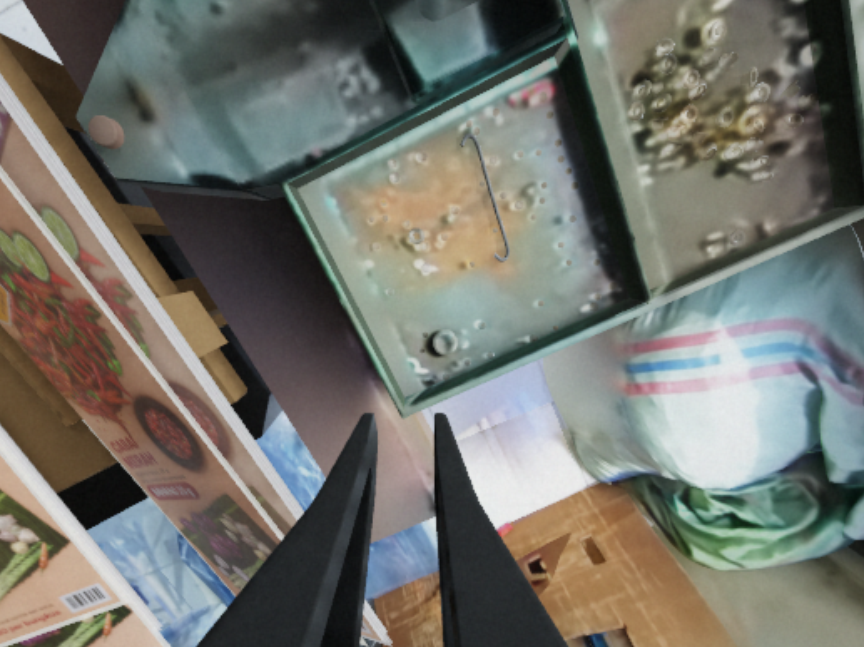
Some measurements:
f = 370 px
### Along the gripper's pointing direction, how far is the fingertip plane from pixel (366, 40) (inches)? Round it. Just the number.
5

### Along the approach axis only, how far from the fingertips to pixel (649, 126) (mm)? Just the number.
135

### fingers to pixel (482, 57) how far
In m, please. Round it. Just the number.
0.15

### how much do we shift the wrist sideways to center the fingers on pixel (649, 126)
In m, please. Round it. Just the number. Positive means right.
0.11

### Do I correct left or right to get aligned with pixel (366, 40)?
left

